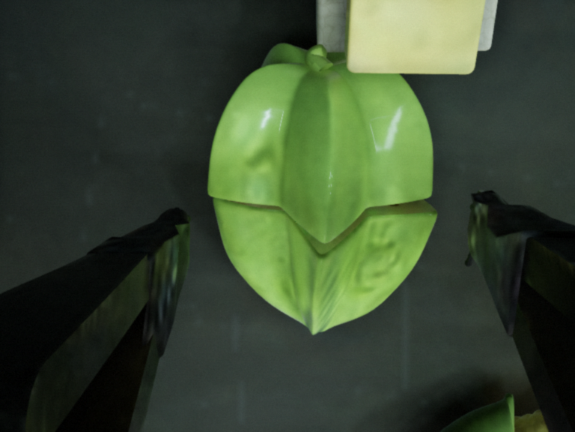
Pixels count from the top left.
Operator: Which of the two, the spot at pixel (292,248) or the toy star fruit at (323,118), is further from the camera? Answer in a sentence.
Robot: When the spot at pixel (292,248) and the toy star fruit at (323,118) are compared by camera distance, the farther is the spot at pixel (292,248).
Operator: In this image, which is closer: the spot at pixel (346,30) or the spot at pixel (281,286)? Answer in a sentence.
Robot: Comparing the spot at pixel (346,30) with the spot at pixel (281,286), the nearer to the camera is the spot at pixel (346,30).
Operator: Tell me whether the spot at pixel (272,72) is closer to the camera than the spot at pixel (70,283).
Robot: No
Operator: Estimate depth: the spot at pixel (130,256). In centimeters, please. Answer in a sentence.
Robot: In this image, the depth of the spot at pixel (130,256) is roughly 12.4 cm.
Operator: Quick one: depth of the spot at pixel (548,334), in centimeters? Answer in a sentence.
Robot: Measured from the camera, the spot at pixel (548,334) is 12.8 cm away.
